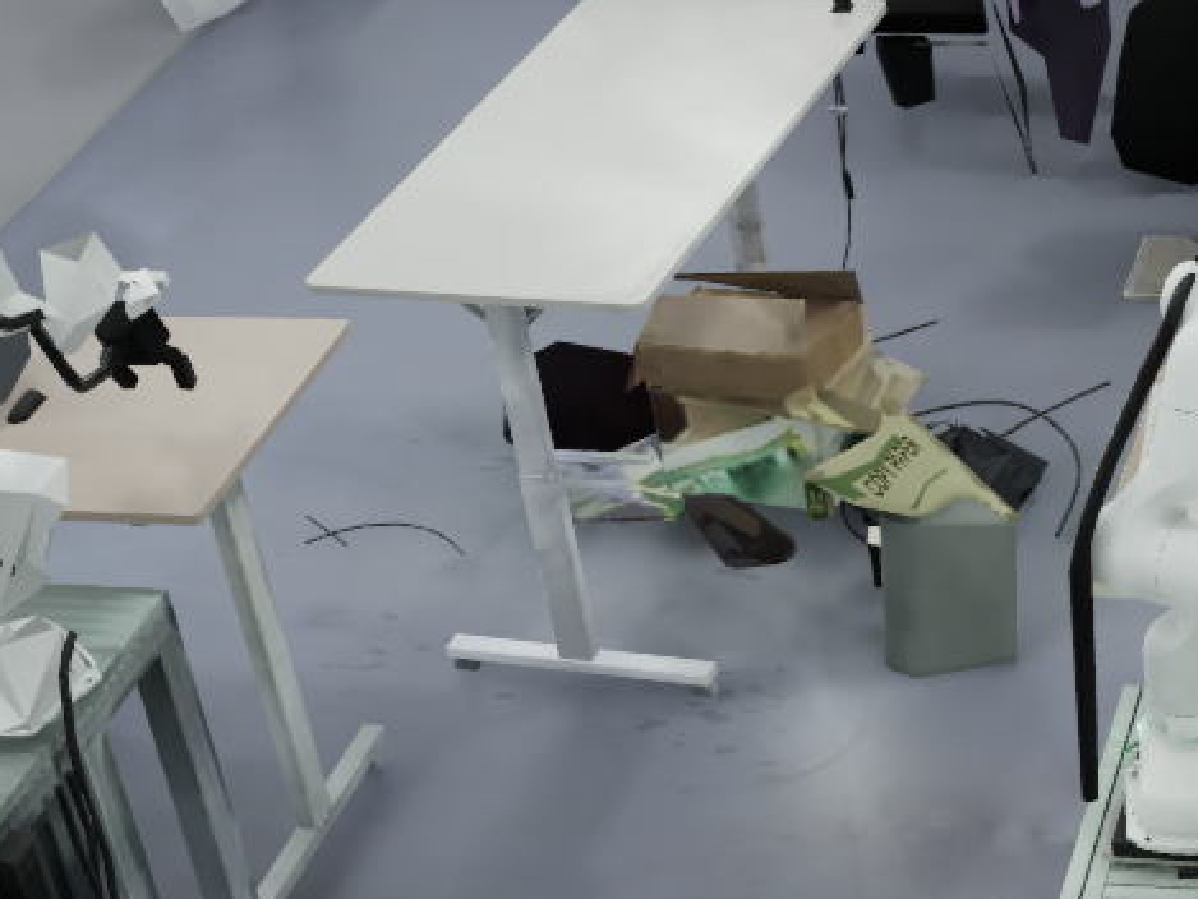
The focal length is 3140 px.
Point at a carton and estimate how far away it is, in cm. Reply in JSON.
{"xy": [831, 310], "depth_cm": 613.3}
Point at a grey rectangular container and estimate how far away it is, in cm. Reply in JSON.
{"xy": [971, 547], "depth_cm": 563.4}
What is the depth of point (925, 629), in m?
5.658
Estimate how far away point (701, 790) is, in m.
5.483
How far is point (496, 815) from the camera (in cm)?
550.3
